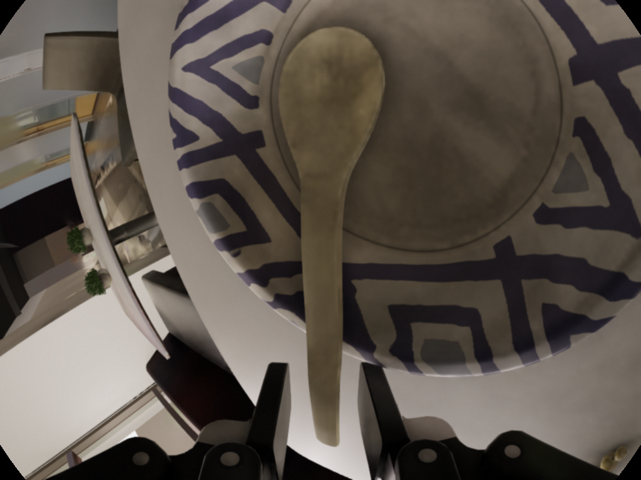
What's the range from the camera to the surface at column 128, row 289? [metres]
0.548 metres

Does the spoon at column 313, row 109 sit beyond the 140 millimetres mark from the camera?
no

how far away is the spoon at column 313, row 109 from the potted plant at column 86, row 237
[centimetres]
113.4 centimetres

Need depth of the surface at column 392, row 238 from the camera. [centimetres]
8.8 centimetres

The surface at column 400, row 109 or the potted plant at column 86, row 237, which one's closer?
the surface at column 400, row 109

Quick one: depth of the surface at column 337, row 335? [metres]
0.070 metres

